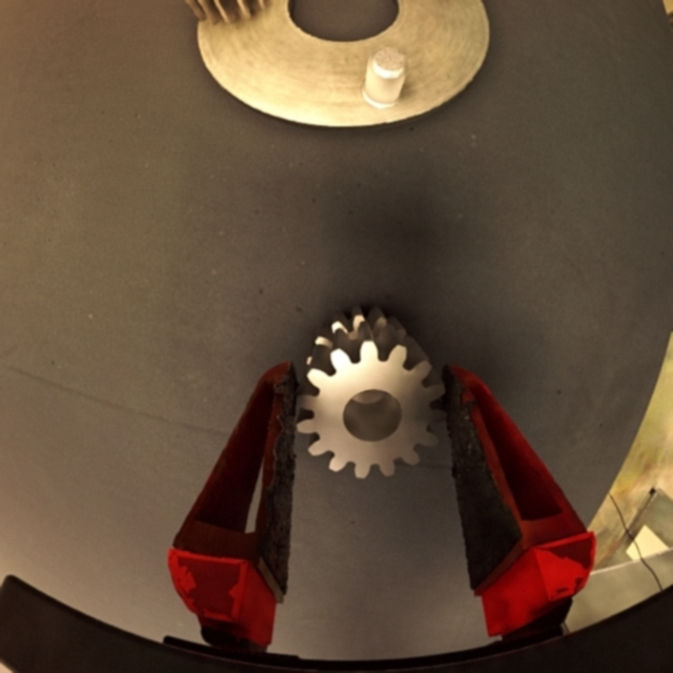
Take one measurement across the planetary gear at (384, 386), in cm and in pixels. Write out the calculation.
True span ≈ 4.2 cm
Edges: (316, 455), (421, 349)
Span in the image = √((421 - 316)² + (455 - 349)²) = 149 px
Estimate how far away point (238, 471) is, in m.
0.07
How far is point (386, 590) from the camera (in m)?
0.19
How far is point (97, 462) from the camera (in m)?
0.17
